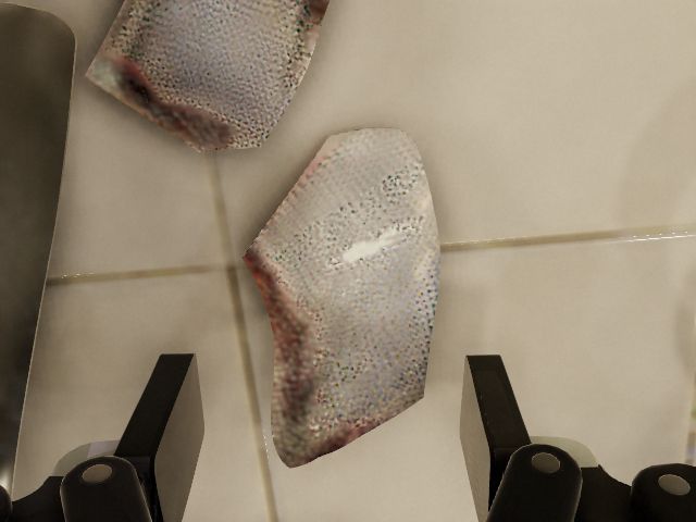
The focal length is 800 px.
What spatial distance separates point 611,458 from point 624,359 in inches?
1.22

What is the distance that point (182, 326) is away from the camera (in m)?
0.192

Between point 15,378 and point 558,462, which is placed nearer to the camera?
point 558,462

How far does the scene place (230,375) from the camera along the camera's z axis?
7.80 inches

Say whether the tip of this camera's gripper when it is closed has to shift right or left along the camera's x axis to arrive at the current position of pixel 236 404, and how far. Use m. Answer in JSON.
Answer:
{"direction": "left", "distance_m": 0.024}

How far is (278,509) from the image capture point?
218 mm

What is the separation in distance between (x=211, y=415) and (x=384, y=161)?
8.2cm

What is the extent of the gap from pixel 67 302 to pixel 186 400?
4.8 centimetres

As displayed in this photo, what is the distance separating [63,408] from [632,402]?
0.472 feet

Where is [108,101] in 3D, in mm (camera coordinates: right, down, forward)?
(-50, -33, 168)

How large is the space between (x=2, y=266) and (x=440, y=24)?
0.108 m

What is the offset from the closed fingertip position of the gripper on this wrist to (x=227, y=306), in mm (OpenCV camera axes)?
(-24, -15, 10)

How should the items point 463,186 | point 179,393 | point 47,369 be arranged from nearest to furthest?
point 179,393, point 463,186, point 47,369

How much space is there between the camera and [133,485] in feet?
0.416

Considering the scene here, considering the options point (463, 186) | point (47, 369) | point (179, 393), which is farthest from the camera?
point (47, 369)

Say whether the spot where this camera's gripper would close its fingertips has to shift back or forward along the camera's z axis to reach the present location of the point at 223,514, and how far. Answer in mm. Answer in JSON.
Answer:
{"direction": "forward", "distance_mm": 39}

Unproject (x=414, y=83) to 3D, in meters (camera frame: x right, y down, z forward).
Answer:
(0.014, -0.037, 0.166)

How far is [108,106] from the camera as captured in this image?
168 millimetres

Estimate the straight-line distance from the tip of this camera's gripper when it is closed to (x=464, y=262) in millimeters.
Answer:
41

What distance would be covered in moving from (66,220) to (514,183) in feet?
0.329

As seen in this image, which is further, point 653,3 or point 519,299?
point 519,299

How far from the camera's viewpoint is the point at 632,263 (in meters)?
0.185

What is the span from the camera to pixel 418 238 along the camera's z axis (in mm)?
171

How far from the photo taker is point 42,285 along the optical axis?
0.178 meters

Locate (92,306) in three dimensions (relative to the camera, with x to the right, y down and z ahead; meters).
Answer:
(-0.060, 0.011, 0.189)

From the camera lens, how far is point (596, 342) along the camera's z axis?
0.195 metres

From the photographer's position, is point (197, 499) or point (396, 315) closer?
point (396, 315)
